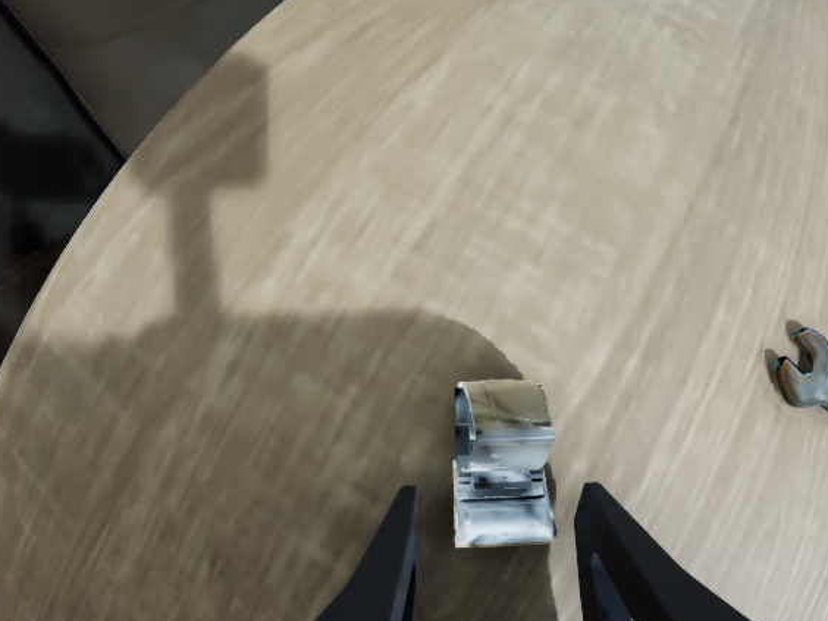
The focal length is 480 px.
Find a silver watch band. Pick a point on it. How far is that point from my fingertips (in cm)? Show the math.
Where the fingertips would meet: at (499, 502), depth ≈ 10.0 cm
Silver watch band: at (511, 451), depth ≈ 8.5 cm
Ahead = object depth − fingertip depth = 8.5 − 10.0 = -1.5 cm
Right of the fingertips ≈ 0.0 cm
Down from the fingertips ≈ -1.4 cm
Total distance = √(ahead² + right² + down²) = √((-1.5)² + 0.0² + (-1.4)²) = 2.1 cm
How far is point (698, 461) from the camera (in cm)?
11.4
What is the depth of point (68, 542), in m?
0.11
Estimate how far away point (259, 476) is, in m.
0.11
